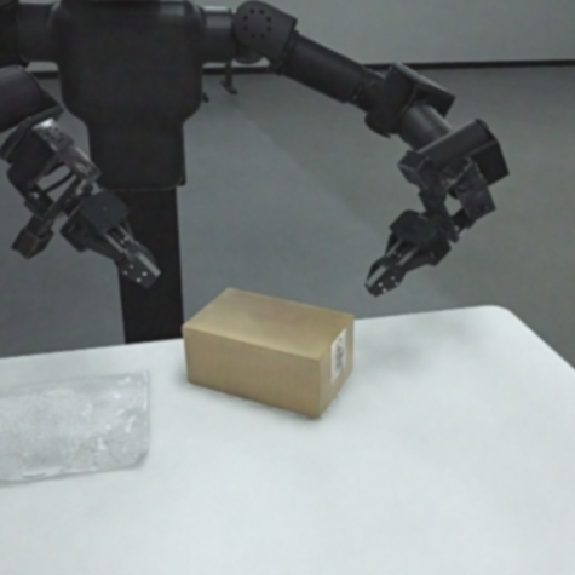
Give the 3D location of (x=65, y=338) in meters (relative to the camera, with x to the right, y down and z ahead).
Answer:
(-0.887, 0.204, 2.784)

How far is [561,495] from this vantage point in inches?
34.27

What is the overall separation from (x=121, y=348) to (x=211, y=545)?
0.462 metres

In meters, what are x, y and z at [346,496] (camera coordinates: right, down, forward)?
(0.074, 0.260, 0.863)

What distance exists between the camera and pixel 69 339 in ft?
9.106

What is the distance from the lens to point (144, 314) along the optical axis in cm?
169.7

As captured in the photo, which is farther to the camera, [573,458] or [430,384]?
[430,384]

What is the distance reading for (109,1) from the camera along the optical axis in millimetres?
1193

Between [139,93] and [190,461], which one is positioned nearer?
[190,461]

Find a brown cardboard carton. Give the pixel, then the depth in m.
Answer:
(272, 346), 0.973 m

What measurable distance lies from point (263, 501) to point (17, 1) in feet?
3.048

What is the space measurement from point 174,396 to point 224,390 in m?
0.075

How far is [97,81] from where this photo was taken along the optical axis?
1.236 metres

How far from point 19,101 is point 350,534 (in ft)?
2.274

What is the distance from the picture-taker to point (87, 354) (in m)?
1.147

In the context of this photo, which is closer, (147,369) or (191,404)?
(191,404)

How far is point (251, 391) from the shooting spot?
3.354 feet

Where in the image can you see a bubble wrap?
(96, 431)

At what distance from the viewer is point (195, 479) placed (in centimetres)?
88.5
